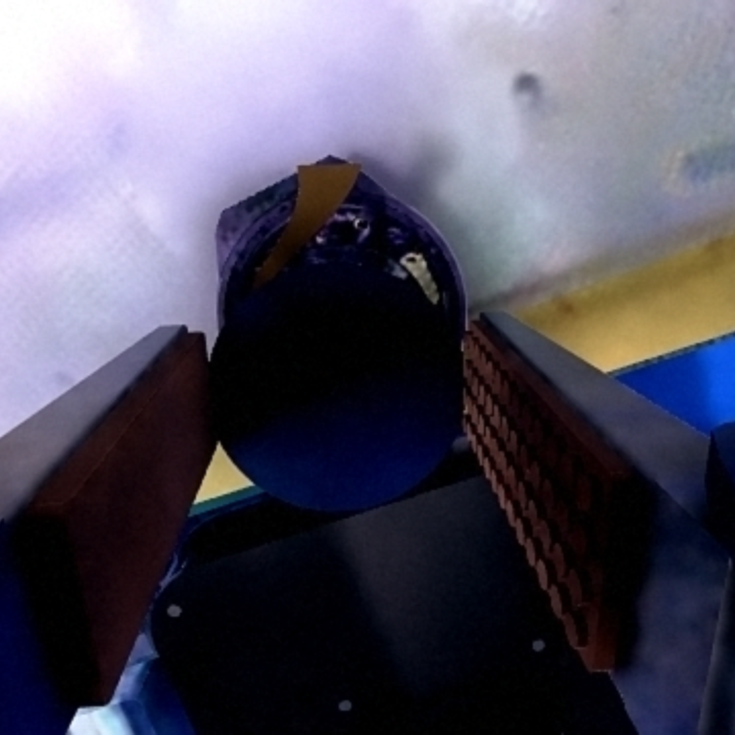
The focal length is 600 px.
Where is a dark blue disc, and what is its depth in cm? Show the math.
Pixel: (329, 350)
Edges: (245, 296), (463, 397)
Apparent size = √((463 - 245)² + (397 - 296)²) = 240 px
Real size ≈ 3.9 cm
Distance = focal length × real size / apparent size = 600 × 3.9 / 240 = 9.8 cm
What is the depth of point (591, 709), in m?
0.594
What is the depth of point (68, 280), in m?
0.117
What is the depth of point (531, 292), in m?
0.122
